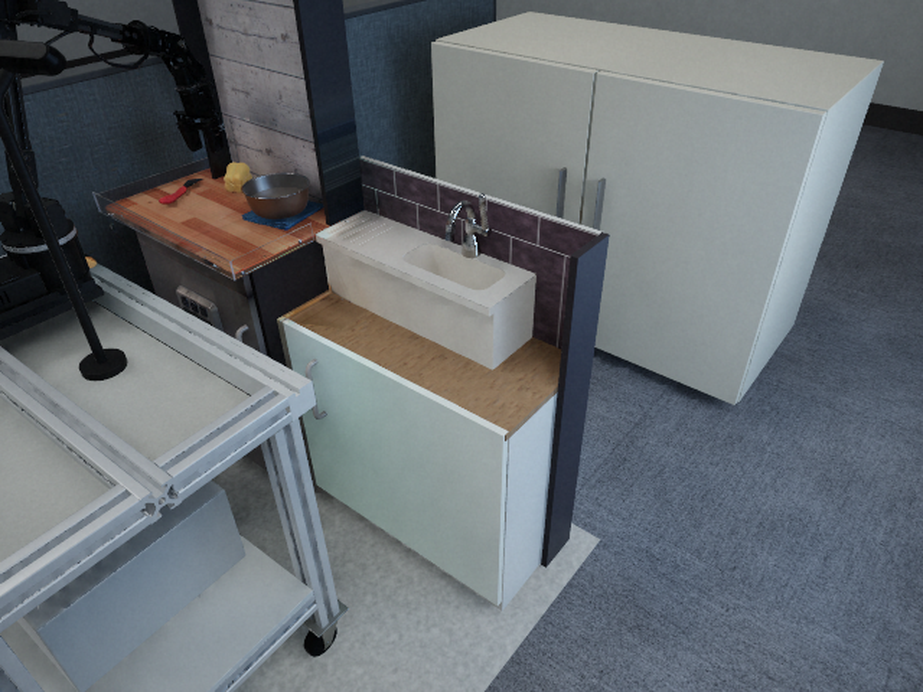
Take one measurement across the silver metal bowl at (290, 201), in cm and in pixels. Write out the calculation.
Real size ≈ 10.7 cm
Edges: (245, 196), (308, 196)
Apparent size = 308 − 245 = 63 px
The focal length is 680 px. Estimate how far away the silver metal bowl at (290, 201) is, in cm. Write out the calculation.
Distance = focal length × real size / apparent size = 680 × 10.7 / 63 = 115.5 cm
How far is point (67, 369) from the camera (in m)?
0.94
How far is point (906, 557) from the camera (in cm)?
128.3
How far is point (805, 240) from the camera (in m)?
1.47
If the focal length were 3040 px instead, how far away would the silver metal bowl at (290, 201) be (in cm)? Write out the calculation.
Distance = focal length × real size / apparent size = 3040 × 10.7 / 63 = 516.3 cm
